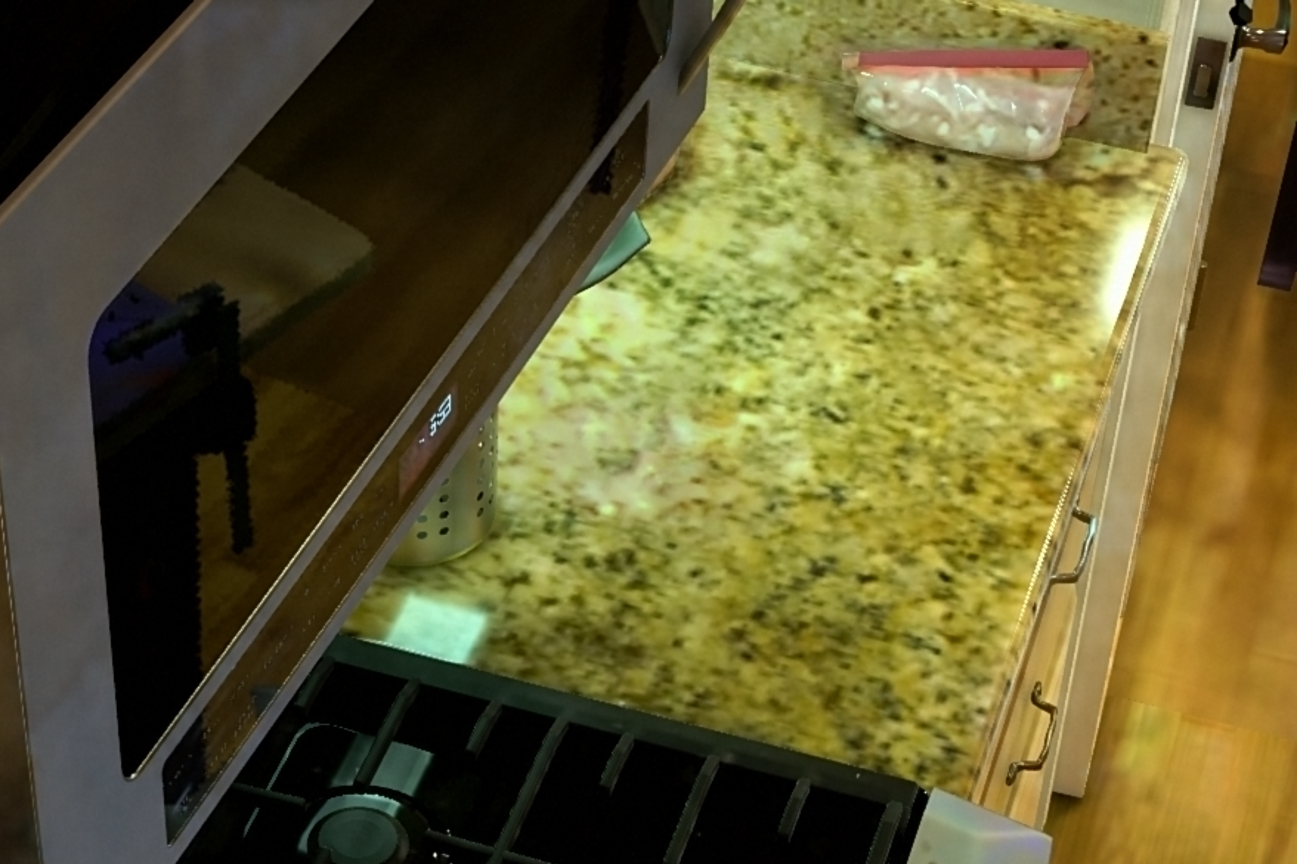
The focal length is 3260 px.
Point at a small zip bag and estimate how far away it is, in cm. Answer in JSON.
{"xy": [910, 83], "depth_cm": 260.0}
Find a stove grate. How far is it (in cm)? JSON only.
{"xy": [525, 693], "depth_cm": 213.6}
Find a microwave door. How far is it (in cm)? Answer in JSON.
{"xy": [327, 257], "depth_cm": 127.2}
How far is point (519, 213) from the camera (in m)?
1.48
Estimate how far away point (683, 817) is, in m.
2.05
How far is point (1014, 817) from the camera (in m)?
2.79
